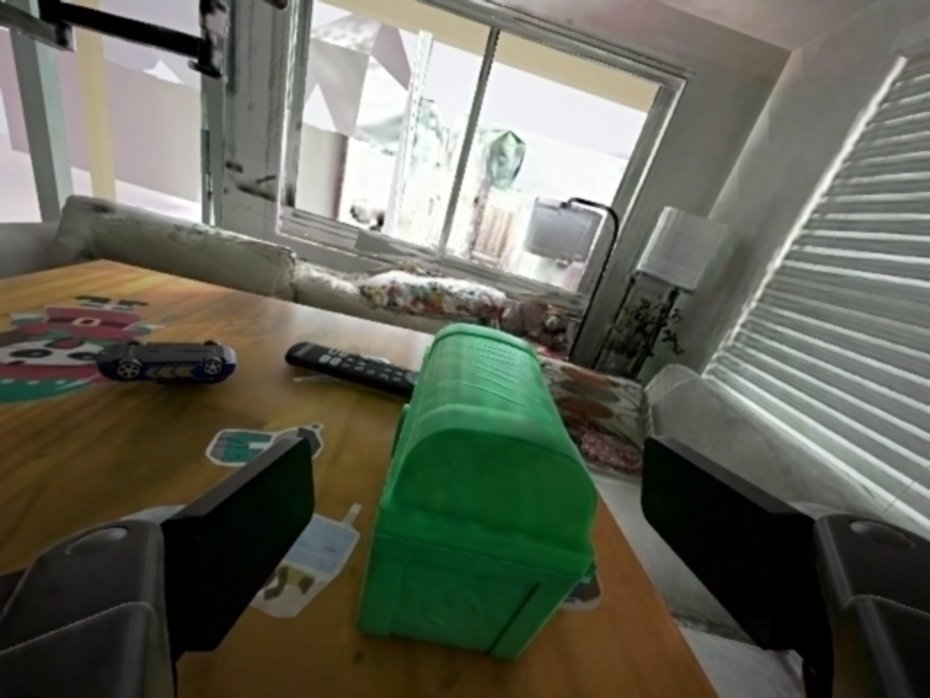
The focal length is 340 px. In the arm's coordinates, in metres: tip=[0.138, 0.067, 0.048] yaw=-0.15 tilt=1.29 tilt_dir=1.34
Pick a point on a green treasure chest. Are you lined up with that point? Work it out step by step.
Green treasure chest: at (471, 435)
Where the gripper would land, going straight down: (449, 523)
Gap right in the picture ≈ 0.000 m
Gap up in the picture ≈ 0.013 m
Picture right, in the arm's axes = (cos(yaw), sin(yaw)) = (cos(-0.15), sin(-0.15)) = (0.989, -0.149)
Picture up, in the arm's axes = (-sin(yaw), cos(yaw)) = (0.149, 0.989)
Move = gap right × picture right + gap up × picture up = 0.000 × (0.989, -0.149) + 0.013 × (0.149, 0.989) = (0.002, 0.013) m
Goal = tip + move = (0.138, 0.067) + (0.002, 0.013) = (0.140, 0.080) m
Distance to move = √(0.002² + 0.013²) = 0.013 m
Lined up (within 0.02 m)? 0.013 < 0.02, so yes
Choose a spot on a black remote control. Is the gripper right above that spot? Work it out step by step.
Black remote control: at (379, 372)
Where the gripper would land, going straight down: (449, 523)
Gap right in the picture ≈ -0.055 m
Gap up in the picture ≈ 0.186 m
Picture right, in the arm's axes = (cos(yaw), sin(yaw)) = (cos(-0.15), sin(-0.15)) = (0.989, -0.149)
Picture up, in the arm's axes = (-sin(yaw), cos(yaw)) = (0.149, 0.989)
Move = gap right × picture right + gap up × picture up = -0.055 × (0.989, -0.149) + 0.186 × (0.149, 0.989) = (-0.027, 0.192) m
Goal = tip + move = (0.138, 0.067) + (-0.027, 0.192) = (0.111, 0.259) m
Distance to move = √((-0.027)² + 0.192²) = 0.194 m
Lined up (within 0.02 m)? 0.194 ≥ 0.02, so no
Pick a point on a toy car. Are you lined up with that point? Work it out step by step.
Toy car: at (170, 368)
Where the gripper would land, going straight down: (449, 523)
Gap right in the picture ≈ -0.177 m
Gap up in the picture ≈ 0.118 m
Picture right, in the arm's axes = (cos(yaw), sin(yaw)) = (cos(-0.15), sin(-0.15)) = (0.989, -0.149)
Picture up, in the arm's axes = (-sin(yaw), cos(yaw)) = (0.149, 0.989)
Move = gap right × picture right + gap up × picture up = -0.177 × (0.989, -0.149) + 0.118 × (0.149, 0.989) = (-0.157, 0.143) m
Goal = tip + move = (0.138, 0.067) + (-0.157, 0.143) = (-0.019, 0.210) m
Distance to move = √((-0.157)² + 0.143²) = 0.212 m
Lined up (within 0.02 m)? 0.212 ≥ 0.02, so no
